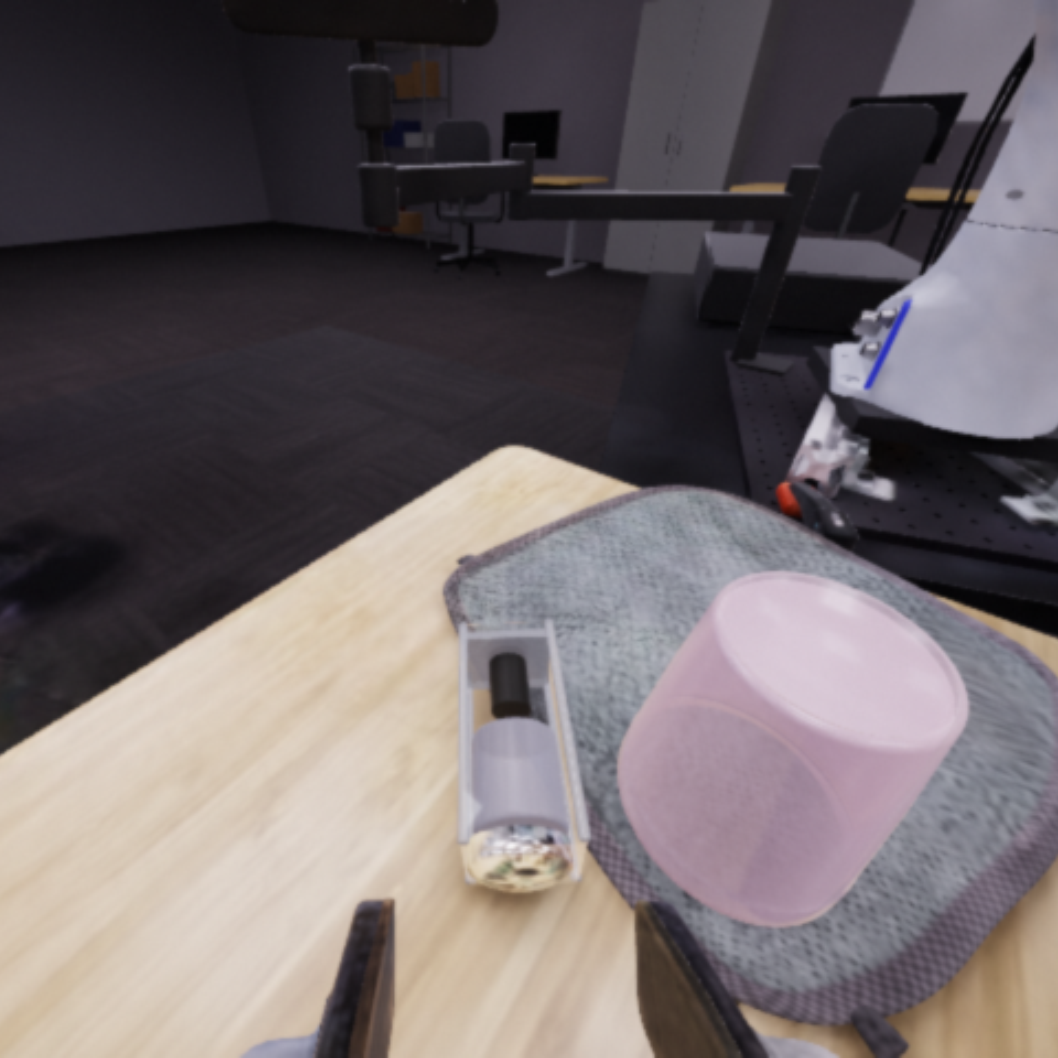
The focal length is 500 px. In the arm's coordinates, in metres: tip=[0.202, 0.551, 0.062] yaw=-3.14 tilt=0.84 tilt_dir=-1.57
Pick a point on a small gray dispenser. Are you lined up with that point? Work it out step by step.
Small gray dispenser: pixel (508, 799)
Where the gripper would land, going straight down: (499, 1010)
Offset right in the image ≈ 0.003 m
Offset up in the image ≈ 0.038 m
Image right, in the arm's axes = (cos(yaw), sin(yaw)) = (cos(-3.14), sin(-3.14)) = (-1.000, -0.002)
Image up, in the arm's axes = (-sin(yaw), cos(yaw)) = (0.002, -1.000)
Move = offset right × image right + offset up × image up = 0.003 × (-1.000, -0.002) + 0.038 × (0.002, -1.000) = (-0.003, -0.038) m
Goal = tip + move = (0.202, 0.551) + (-0.003, -0.038) = (0.199, 0.513) m
Distance to move = √((-0.003)² + (-0.038)²) = 0.038 m
Lined up (within 0.02 m)? 0.038 ≥ 0.02, so no
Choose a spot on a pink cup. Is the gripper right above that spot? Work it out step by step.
Pink cup: pixel (794, 735)
Where the gripper would land, going straight down: (499, 1010)
Offset right in the image ≈ 0.063 m
Offset up in the image ≈ 0.031 m
Image right, in the arm's axes = (cos(yaw), sin(yaw)) = (cos(-3.14), sin(-3.14)) = (-1.000, -0.002)
Image up, in the arm's axes = (-sin(yaw), cos(yaw)) = (0.002, -1.000)
Move = offset right × image right + offset up × image up = 0.063 × (-1.000, -0.002) + 0.031 × (0.002, -1.000) = (-0.063, -0.031) m
Goal = tip + move = (0.202, 0.551) + (-0.063, -0.031) = (0.139, 0.520) m
Distance to move = √((-0.063)² + (-0.031)²) = 0.070 m
Lined up (within 0.02 m)? 0.070 ≥ 0.02, so no
